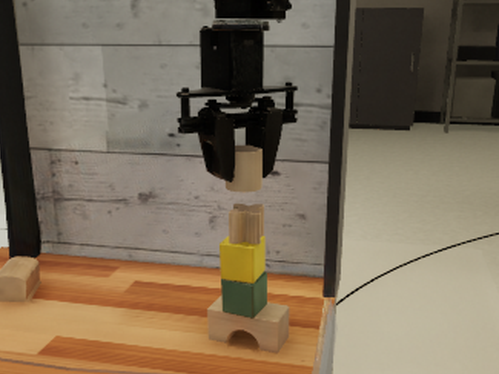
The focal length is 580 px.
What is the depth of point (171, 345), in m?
0.47
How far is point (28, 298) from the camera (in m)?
0.55
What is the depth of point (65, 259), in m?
0.65
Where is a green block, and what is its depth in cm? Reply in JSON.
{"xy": [247, 298], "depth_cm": 45.1}
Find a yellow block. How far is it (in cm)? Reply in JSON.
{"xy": [246, 267], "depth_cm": 44.3}
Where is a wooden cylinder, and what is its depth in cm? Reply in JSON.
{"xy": [251, 180], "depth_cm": 43.0}
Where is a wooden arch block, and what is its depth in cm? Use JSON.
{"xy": [272, 336], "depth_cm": 45.8}
